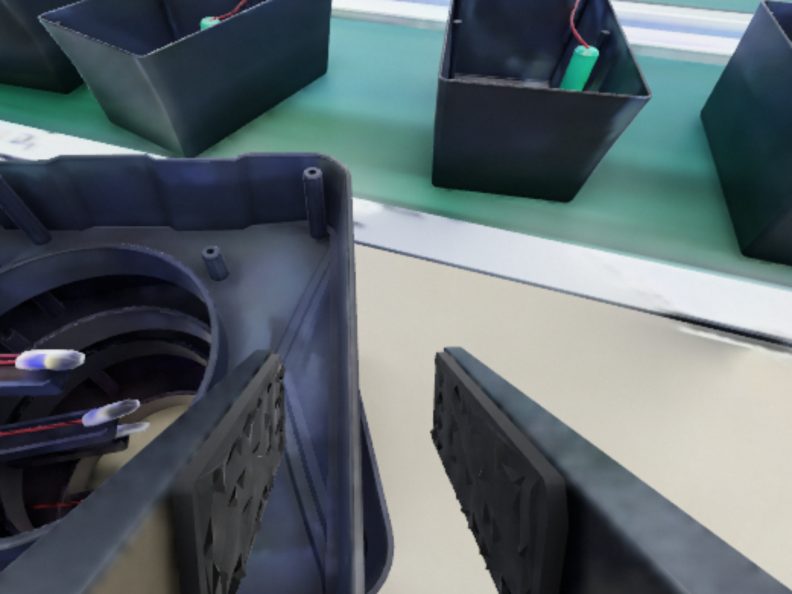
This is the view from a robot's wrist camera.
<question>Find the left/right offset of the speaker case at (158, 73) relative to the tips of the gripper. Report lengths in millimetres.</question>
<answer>left 163 millimetres</answer>
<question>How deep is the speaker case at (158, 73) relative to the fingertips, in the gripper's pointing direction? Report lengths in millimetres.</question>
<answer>286 millimetres</answer>
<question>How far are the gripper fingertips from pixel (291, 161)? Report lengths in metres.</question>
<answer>0.106 metres</answer>
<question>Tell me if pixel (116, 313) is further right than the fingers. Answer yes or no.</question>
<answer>no</answer>
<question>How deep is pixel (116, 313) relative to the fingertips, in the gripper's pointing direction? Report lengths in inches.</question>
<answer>3.7 inches</answer>
